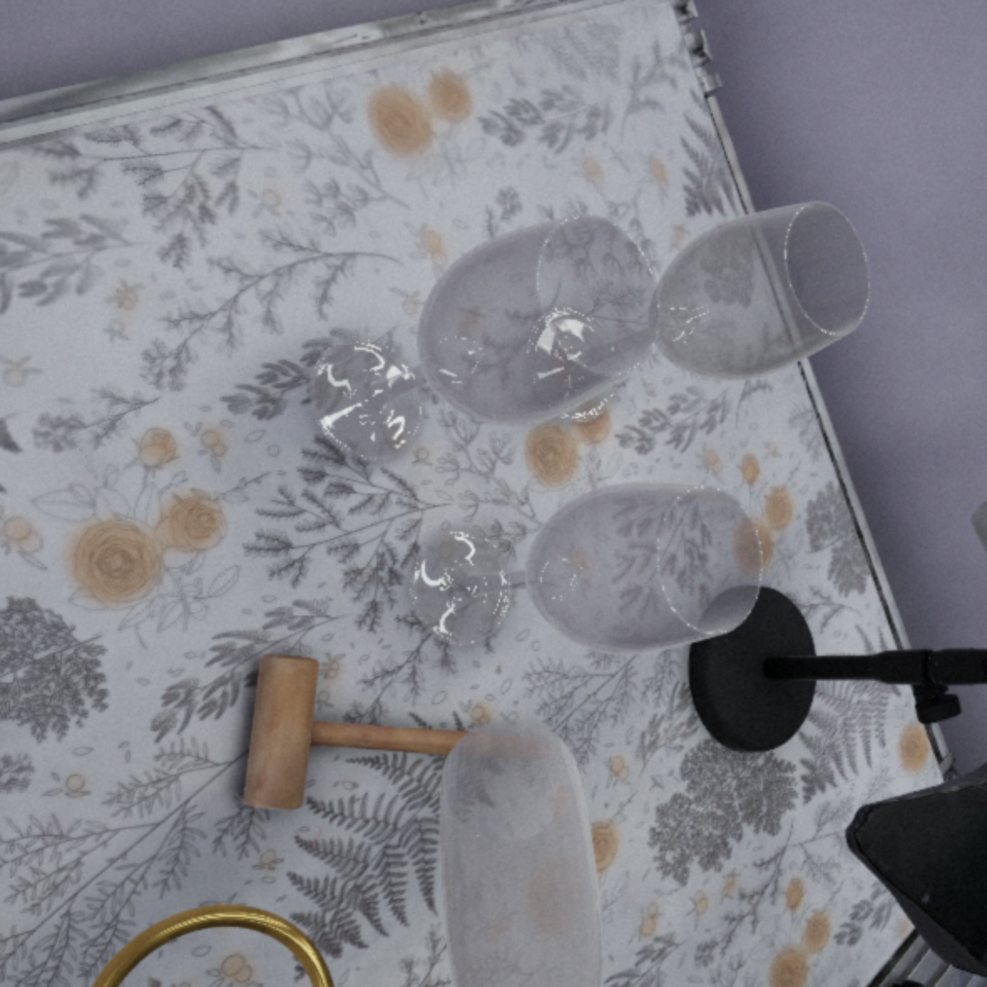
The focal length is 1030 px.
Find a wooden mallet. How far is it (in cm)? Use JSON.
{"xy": [291, 726], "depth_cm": 49.3}
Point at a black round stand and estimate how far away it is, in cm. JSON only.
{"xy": [756, 676], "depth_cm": 69.5}
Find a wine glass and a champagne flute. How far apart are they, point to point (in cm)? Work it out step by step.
Wine glass: at (725, 327), depth ≈ 49.2 cm
Champagne flute: at (512, 971), depth ≈ 26.0 cm
Offset in the image plane ≈ 24.5 cm
Depth offset = 49.2 - 26.0 = 23.2 cm
Total distance = √(offset in the image plane² + depth offset²) = √(24.5² + 23.2²) = 33.7 cm
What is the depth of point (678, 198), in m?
0.700
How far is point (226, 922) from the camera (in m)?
0.210
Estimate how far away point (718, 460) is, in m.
0.712
